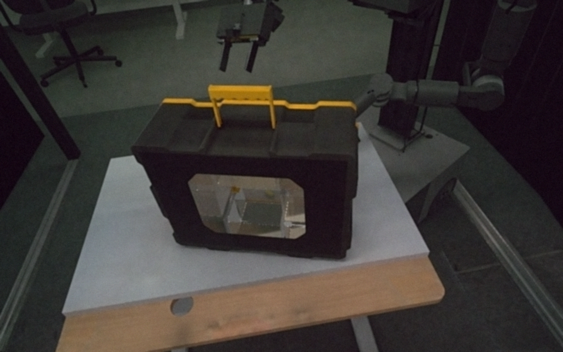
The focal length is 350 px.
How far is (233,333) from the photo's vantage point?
2.298ft

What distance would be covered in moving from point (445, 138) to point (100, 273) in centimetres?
138.5

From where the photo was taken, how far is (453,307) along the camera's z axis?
4.312 ft

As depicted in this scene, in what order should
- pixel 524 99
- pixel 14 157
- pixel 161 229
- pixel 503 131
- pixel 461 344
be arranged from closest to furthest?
pixel 161 229 → pixel 461 344 → pixel 524 99 → pixel 503 131 → pixel 14 157

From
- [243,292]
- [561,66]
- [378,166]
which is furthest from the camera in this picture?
[561,66]

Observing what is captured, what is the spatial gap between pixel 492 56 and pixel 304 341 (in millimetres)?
1066

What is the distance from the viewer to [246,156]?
0.592 metres

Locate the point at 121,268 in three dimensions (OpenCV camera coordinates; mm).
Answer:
(-366, 212, 804)

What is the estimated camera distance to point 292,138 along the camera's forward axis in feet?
1.967

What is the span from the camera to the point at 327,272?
775mm

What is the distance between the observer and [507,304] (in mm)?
1308

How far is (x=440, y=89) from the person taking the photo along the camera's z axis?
87.1cm

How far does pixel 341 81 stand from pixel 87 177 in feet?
5.852

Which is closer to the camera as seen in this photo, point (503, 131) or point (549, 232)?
point (549, 232)

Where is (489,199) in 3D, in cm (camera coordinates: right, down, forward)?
(99.0, 11.4, 166.8)

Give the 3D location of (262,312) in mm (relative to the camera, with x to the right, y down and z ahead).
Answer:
(-39, 282, 727)

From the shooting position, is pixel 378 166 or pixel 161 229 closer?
pixel 161 229

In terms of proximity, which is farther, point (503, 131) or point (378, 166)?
point (503, 131)

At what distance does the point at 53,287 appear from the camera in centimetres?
150.6

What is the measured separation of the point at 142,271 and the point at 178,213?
7.13 inches

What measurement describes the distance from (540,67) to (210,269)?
160.2cm

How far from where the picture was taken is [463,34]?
2015mm

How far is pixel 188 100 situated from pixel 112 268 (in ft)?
1.404
